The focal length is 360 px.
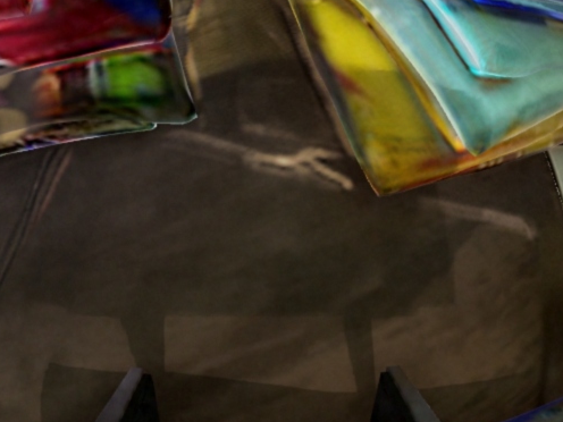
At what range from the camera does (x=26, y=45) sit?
0.246 ft

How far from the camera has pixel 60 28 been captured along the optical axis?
0.075 metres

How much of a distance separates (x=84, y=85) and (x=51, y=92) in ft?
0.040

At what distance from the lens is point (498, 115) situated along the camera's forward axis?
0.328 ft

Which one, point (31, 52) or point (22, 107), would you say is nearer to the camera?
point (31, 52)

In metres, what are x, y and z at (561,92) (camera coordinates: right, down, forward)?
(0.111, -0.045, 0.109)

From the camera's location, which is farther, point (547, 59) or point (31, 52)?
point (547, 59)

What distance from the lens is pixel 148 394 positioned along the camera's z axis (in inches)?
3.31

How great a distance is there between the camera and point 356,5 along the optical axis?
136mm

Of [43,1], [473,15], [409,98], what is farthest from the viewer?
[409,98]

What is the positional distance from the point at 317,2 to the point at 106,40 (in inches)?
3.56

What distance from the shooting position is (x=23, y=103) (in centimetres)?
9.7

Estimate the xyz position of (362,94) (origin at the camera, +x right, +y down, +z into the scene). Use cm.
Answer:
(3.0, -4.2, 12.6)

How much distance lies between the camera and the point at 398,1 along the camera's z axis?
11.2 centimetres

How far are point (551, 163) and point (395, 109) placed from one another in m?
0.099

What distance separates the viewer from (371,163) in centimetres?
12.1

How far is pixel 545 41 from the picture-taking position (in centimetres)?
10.2

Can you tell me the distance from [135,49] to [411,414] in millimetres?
134

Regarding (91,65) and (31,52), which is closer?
(31,52)

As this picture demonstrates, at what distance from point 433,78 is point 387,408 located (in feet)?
0.328

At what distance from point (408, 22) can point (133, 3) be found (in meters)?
0.089

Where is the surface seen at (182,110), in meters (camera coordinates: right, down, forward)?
(-0.033, -0.033, 0.114)

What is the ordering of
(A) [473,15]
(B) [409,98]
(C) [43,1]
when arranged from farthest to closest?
(B) [409,98], (A) [473,15], (C) [43,1]
